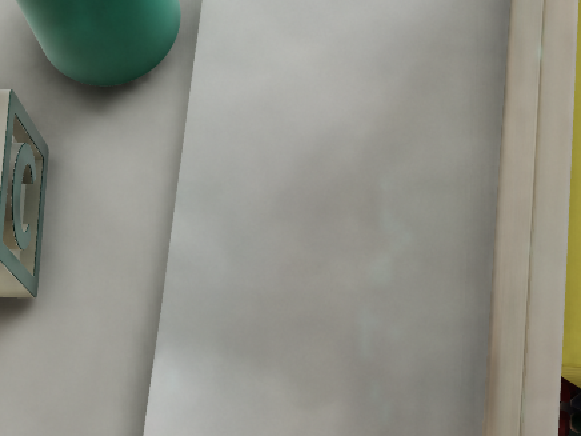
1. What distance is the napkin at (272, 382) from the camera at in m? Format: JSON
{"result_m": 0.234}
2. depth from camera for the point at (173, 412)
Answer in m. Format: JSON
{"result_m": 0.230}
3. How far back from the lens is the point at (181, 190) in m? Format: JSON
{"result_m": 0.246}
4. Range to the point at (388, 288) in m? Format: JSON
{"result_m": 0.240}
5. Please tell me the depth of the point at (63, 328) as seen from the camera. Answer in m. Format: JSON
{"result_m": 0.244}
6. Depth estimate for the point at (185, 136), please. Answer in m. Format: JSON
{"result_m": 0.250}
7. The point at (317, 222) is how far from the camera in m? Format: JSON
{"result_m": 0.244}
